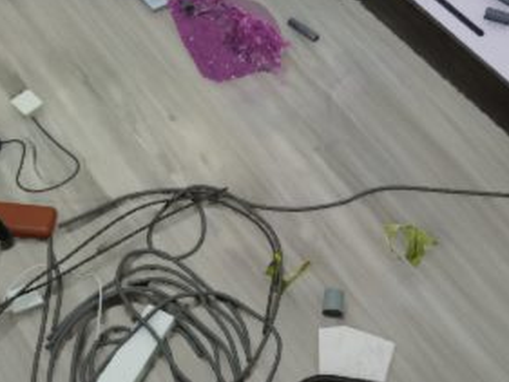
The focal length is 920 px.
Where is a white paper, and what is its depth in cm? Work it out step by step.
Location: (345, 344)
Edge pixels: (318, 348), (390, 357)
Span in the image = √((390 − 318)² + (357 − 348)²) = 73 px
True span ≈ 14.9 cm
Distance from the camera = focal length × true span ÷ span in the image = 920 × 14.9 ÷ 73 = 187.8 cm
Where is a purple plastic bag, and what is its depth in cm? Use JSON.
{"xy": [232, 47], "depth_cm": 225.3}
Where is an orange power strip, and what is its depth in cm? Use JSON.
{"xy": [9, 223], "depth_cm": 192.9}
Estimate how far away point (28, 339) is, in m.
1.83
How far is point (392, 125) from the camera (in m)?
2.23
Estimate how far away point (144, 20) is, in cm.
233.4
